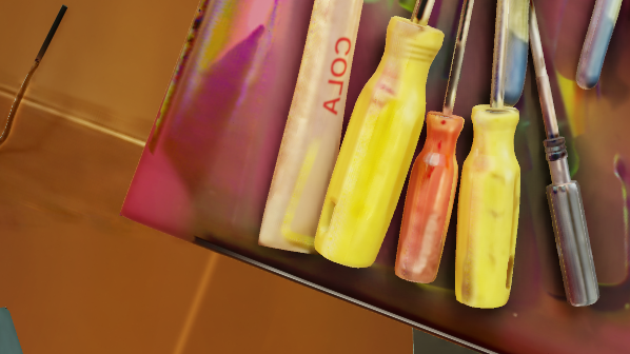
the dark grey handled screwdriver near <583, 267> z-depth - 0.533 meters
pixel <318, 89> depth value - 0.527 meters
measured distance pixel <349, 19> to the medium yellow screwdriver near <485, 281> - 0.133 meters
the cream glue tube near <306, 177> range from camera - 0.540 meters
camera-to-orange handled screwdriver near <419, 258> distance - 0.532 meters
